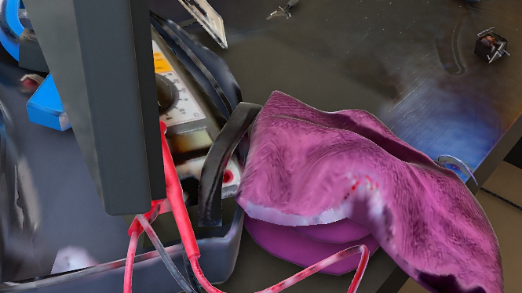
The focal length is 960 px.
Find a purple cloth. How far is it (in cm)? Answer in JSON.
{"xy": [297, 212], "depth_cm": 52.3}
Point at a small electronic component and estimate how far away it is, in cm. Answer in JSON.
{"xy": [485, 44], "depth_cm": 71.4}
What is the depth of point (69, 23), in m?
0.296
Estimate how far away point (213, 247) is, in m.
0.515
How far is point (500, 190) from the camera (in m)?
1.668
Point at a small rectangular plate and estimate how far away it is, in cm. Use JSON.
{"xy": [211, 24], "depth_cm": 71.0}
